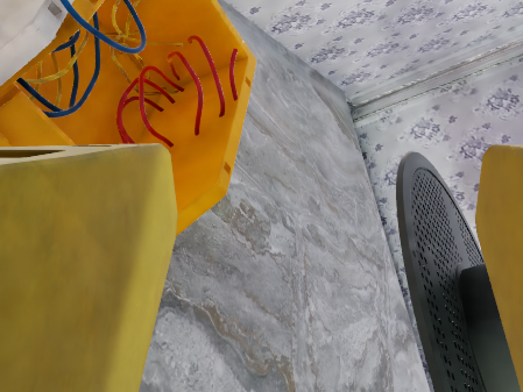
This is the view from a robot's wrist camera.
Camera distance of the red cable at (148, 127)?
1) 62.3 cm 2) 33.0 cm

2) 33.0 cm

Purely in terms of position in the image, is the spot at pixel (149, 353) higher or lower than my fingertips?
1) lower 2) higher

1) lower

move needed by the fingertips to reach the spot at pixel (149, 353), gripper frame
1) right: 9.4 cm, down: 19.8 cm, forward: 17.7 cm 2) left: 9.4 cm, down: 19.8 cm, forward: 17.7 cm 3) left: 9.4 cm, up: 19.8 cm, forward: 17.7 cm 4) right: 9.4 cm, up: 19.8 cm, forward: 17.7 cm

2) left: 9.4 cm, down: 19.8 cm, forward: 17.7 cm

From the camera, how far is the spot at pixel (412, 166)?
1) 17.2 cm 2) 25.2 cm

2) 25.2 cm

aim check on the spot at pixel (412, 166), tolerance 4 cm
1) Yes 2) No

2) No

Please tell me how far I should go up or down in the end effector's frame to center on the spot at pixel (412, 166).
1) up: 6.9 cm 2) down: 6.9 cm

2) down: 6.9 cm

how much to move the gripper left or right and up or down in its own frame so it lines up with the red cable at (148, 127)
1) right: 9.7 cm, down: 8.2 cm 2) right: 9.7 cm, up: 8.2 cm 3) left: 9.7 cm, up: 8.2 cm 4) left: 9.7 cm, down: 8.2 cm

4) left: 9.7 cm, down: 8.2 cm

